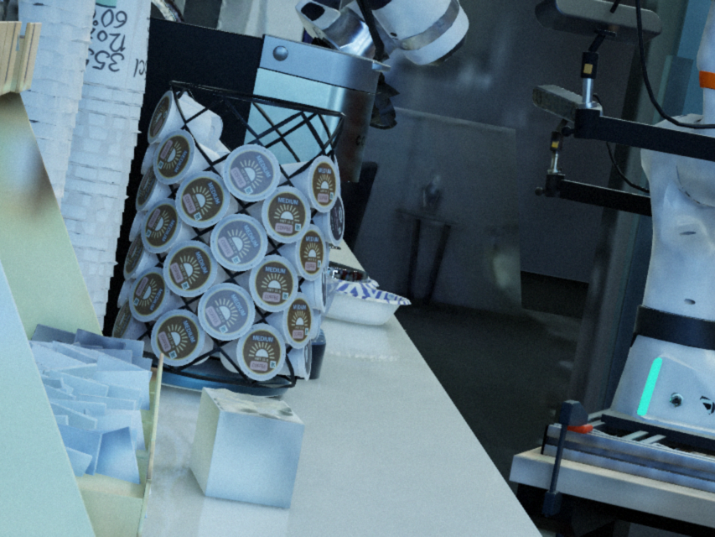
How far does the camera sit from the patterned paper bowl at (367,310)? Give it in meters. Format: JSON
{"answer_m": 3.30}

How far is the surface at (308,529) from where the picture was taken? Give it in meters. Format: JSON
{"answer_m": 1.86}

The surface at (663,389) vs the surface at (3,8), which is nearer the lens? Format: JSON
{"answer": "surface at (3,8)"}

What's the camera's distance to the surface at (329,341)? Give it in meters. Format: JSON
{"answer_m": 3.06}

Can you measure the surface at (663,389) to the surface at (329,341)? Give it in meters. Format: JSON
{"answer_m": 0.49}

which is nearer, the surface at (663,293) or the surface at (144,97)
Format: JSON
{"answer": "surface at (144,97)"}

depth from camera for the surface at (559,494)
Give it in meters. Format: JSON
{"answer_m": 3.11}

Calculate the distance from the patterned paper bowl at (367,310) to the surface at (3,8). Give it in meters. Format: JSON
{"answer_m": 1.50}

